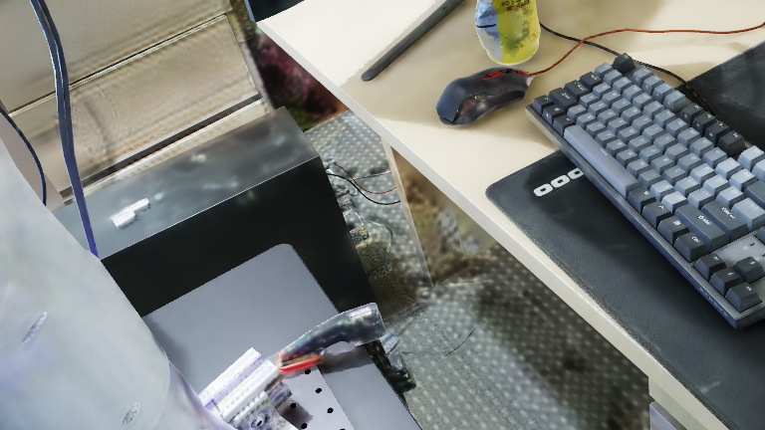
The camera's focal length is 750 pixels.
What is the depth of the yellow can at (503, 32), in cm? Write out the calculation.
Actual span ≈ 7.6 cm
Edge pixels: (477, 32), (539, 32)
Apparent span = 539 − 477 = 62 px
Distance from the camera = focal length × actual span / apparent span = 750 × 7.6 / 62 = 91.9 cm
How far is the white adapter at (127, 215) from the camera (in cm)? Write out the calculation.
Actual span ≈ 7.7 cm
Edge pixels: (115, 224), (149, 201)
Apparent span = √((149 − 115)² + (224 − 201)²) = 41 px
Distance from the camera = focal length × actual span / apparent span = 750 × 7.7 / 41 = 140.9 cm
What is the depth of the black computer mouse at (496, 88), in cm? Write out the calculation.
Actual span ≈ 12.2 cm
Edge pixels: (436, 109), (533, 77)
Apparent span = √((533 − 436)² + (109 − 77)²) = 102 px
Distance from the camera = focal length × actual span / apparent span = 750 × 12.2 / 102 = 89.7 cm
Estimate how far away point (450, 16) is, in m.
1.078
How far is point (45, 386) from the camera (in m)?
0.350
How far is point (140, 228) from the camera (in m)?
1.449
